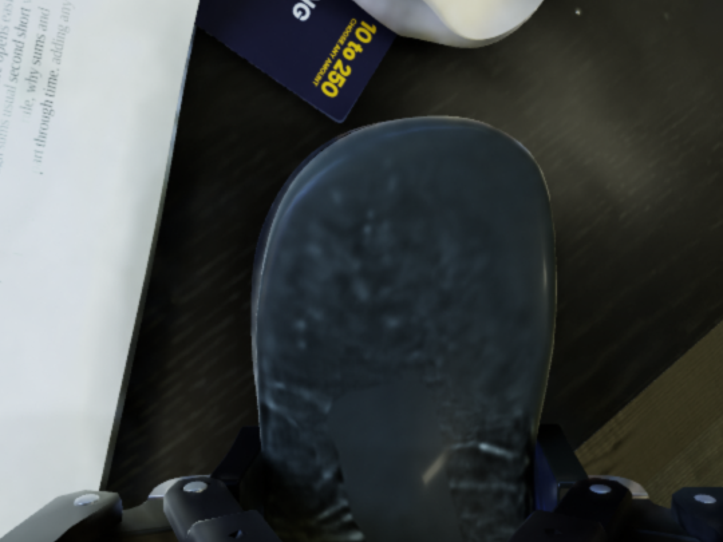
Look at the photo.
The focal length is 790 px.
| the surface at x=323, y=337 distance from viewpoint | 177 millimetres |
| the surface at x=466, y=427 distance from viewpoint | 178 millimetres |
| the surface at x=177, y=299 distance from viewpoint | 215 millimetres |
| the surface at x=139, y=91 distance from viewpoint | 200 millimetres |
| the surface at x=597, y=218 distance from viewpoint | 257 millimetres |
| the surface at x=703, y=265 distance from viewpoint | 275 millimetres |
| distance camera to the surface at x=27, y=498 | 205 millimetres |
